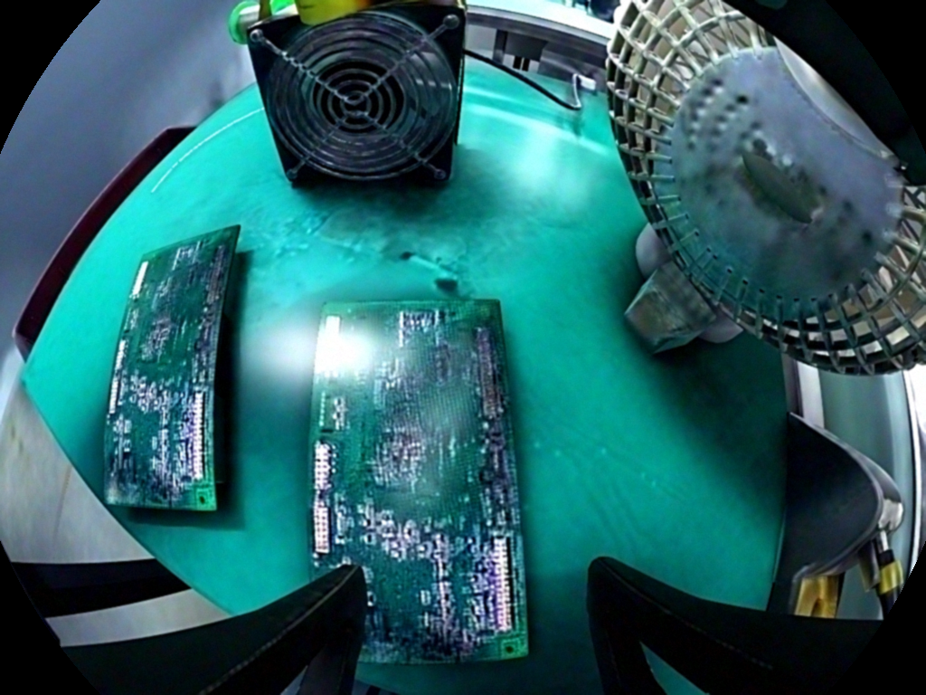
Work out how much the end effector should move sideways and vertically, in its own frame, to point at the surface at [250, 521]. left: 104 millimetres / down: 28 millimetres
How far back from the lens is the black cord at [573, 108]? 174 millimetres
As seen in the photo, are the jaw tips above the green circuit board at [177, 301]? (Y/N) N
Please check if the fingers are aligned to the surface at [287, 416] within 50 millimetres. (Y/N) N
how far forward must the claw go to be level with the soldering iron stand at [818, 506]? 35 millimetres
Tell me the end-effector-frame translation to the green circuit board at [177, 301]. left: 167 millimetres / up: 78 millimetres / forward: 86 millimetres
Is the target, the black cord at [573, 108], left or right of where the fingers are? right
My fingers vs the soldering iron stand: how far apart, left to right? right: 208 millimetres
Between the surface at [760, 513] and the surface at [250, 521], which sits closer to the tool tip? the surface at [250, 521]
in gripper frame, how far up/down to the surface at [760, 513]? down: 51 millimetres
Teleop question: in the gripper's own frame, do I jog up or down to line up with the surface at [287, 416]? up
